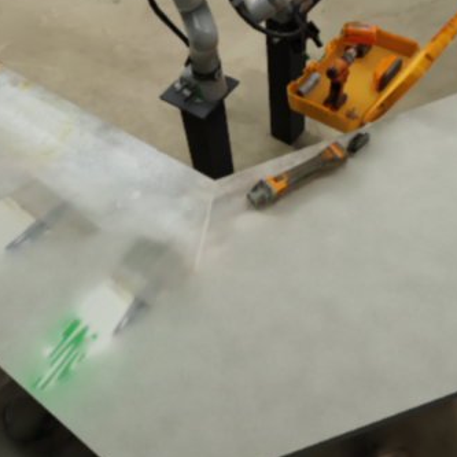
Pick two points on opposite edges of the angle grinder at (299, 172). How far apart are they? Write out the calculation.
True span ≈ 35.1 cm
Edge pixels: (248, 200), (345, 149)
Apparent span = √((345 - 248)² + (200 - 149)²) = 110 px
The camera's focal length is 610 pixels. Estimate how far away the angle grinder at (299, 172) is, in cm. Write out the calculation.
Distance = focal length · true span / apparent span = 610 · 35.1 / 110 = 194.6 cm
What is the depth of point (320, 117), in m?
2.388
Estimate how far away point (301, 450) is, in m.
1.551
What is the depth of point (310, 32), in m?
2.302
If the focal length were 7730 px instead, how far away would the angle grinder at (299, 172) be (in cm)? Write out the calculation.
Distance = focal length · true span / apparent span = 7730 · 35.1 / 110 = 2466.6 cm
